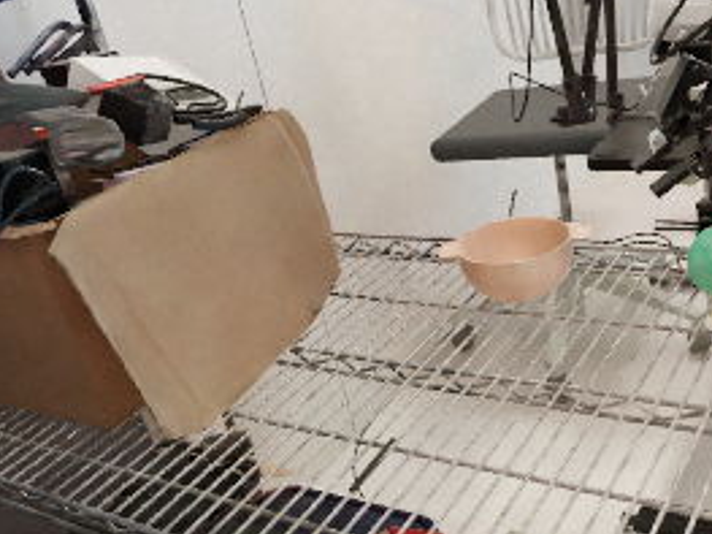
Q1. What is the depth value of the peach bowl at (540, 245)? I need it in metres.
A1. About 0.91 m.

Q2. What is the depth value of the surface at (52, 397)? I need it in metres.
A2. About 0.84 m.

Q3. What is the depth value of the surface at (282, 340)? I need it in metres.
A3. About 0.86 m.

